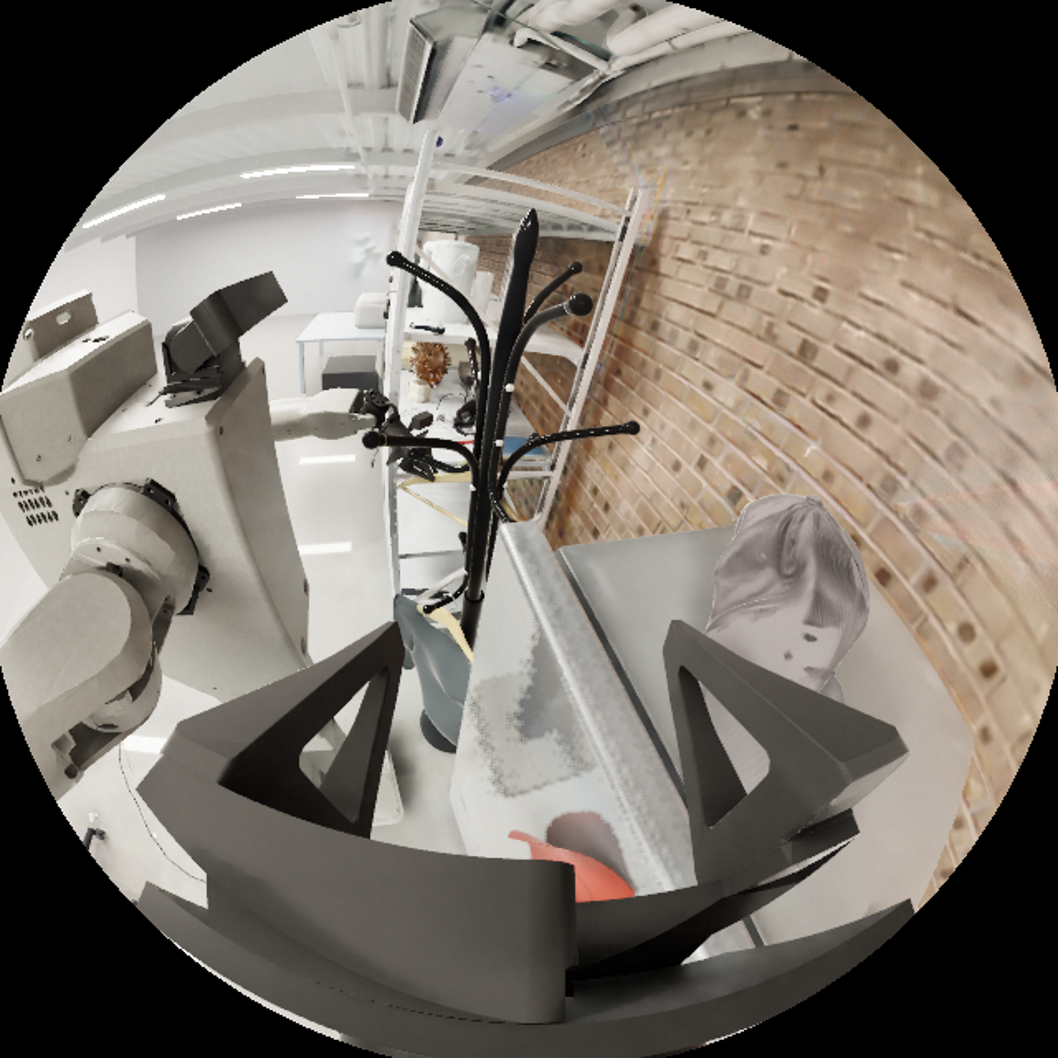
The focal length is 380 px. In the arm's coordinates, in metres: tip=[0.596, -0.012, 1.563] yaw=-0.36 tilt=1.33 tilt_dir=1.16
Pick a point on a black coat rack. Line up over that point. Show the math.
Black coat rack: pixel (505, 372)
Spot straight below the gripper: (443, 832)
Offset right in the picture ≈ -0.029 m, after correcting for the viewing angle (in raw pixels, the point is right of the landing spot)
Offset up in the picture ≈ 0.427 m
Picture right, in the arm's axes = (cos(yaw), sin(yaw)) = (cos(-0.36), sin(-0.36)) = (0.936, -0.352)
Picture up, in the arm's axes = (-sin(yaw), cos(yaw)) = (0.352, 0.936)
Move = offset right × picture right + offset up × picture up = -0.029 × (0.936, -0.352) + 0.427 × (0.352, 0.936) = (0.123, 0.410) m
New position = tip + move = (0.596, -0.012) + (0.123, 0.410) = (0.719, 0.398) m
Distance to move = √(0.123² + 0.410²) = 0.428 m
Lined up before the move (within 0.02 m)? 0.428 ≥ 0.02, so no
